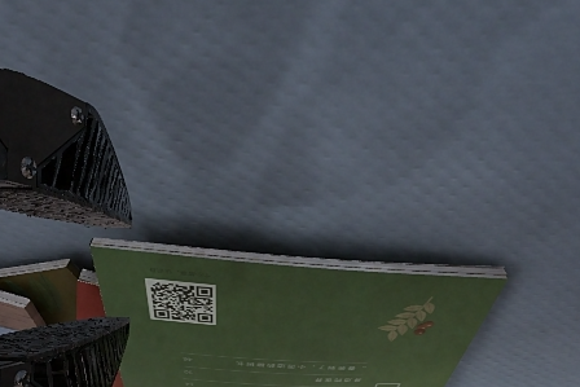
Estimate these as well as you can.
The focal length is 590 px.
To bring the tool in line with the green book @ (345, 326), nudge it right.
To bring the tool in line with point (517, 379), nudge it right.
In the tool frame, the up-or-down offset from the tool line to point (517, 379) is 6 cm down.
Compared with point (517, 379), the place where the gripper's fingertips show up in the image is higher.
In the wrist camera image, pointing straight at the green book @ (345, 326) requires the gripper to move down.
